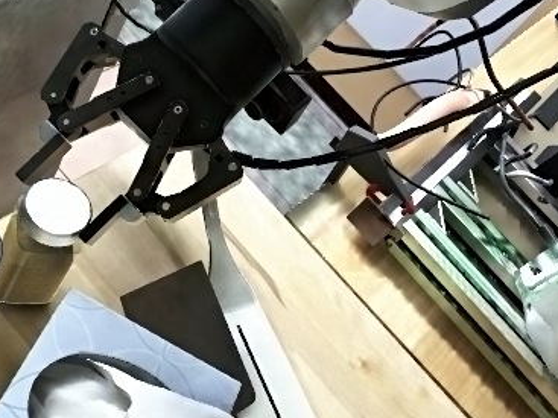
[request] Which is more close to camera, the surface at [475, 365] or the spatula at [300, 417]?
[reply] the spatula at [300, 417]
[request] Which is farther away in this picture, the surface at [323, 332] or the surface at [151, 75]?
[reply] the surface at [323, 332]
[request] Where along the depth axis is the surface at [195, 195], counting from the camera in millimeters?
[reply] 467 millimetres
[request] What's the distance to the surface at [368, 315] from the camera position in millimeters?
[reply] 679 millimetres
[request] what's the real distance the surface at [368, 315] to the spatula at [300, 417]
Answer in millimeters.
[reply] 129 millimetres
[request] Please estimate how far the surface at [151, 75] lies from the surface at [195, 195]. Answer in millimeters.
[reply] 80 millimetres
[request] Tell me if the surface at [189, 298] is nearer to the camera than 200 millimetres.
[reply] no
